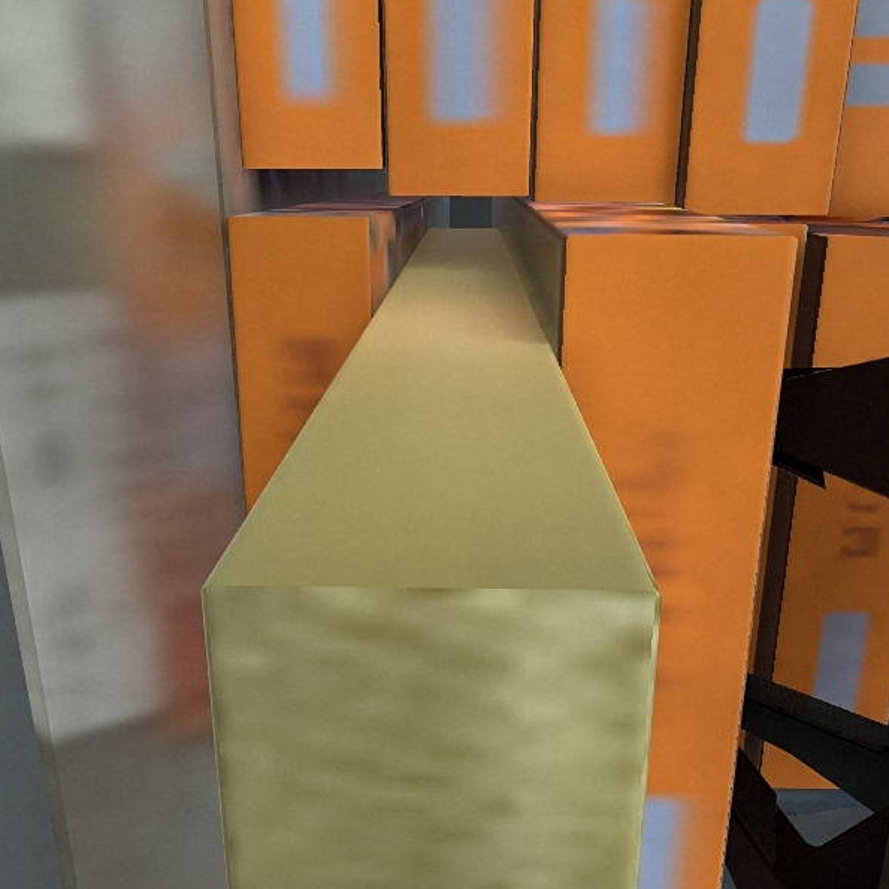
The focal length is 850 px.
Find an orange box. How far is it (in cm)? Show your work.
Location: (480, 72)
Edges: (384, 72), (534, 72)
Size in the image = 534 - 384 = 150 px
True size: about 3.0 cm
Depth = focal length * true size / size in the image = 850 * 3.0 / 150 = 17.0 cm
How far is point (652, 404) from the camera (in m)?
0.110
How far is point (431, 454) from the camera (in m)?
0.068
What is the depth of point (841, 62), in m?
0.164
